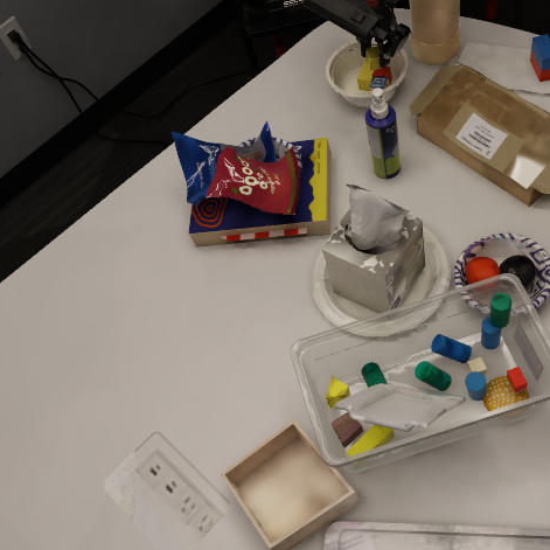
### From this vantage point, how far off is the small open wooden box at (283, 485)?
About 3 feet

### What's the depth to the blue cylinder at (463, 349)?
About 4 feet

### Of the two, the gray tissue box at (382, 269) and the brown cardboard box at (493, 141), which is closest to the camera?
The gray tissue box

